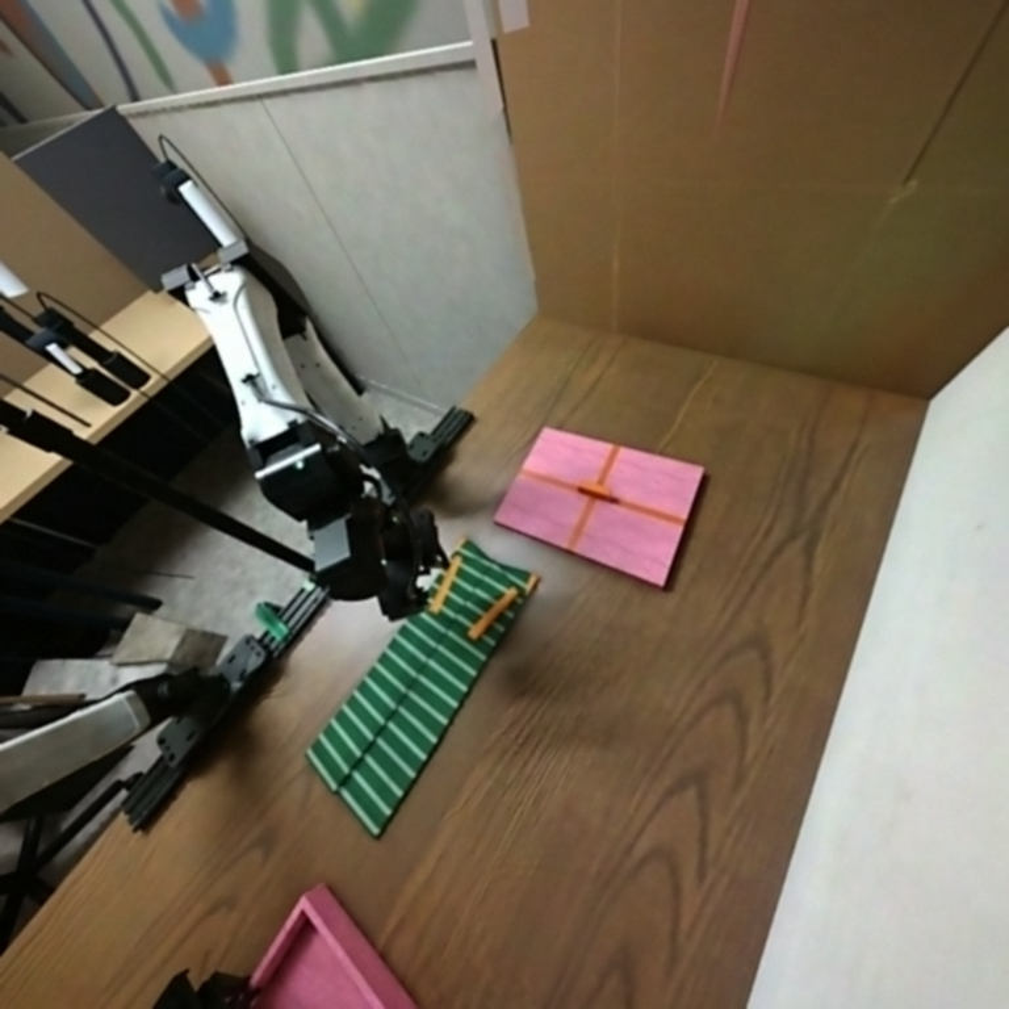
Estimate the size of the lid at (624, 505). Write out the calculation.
Actual size: about 30.4 cm
Endpoints: (523, 466), (683, 529)
Apparent size = sqrt((683 - 523)^2 + (529 - 466)^2) = 172 px
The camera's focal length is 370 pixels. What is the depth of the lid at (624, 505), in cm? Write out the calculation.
Distance from the camera = focal length * actual size / apparent size = 370 * 30.4 / 172 = 65.4 cm
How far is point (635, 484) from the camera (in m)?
0.660
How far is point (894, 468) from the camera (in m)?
0.594
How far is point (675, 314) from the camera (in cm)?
76.4
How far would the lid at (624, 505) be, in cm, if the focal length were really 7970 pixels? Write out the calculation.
Distance from the camera = focal length * actual size / apparent size = 7970 * 30.4 / 172 = 1408.7 cm
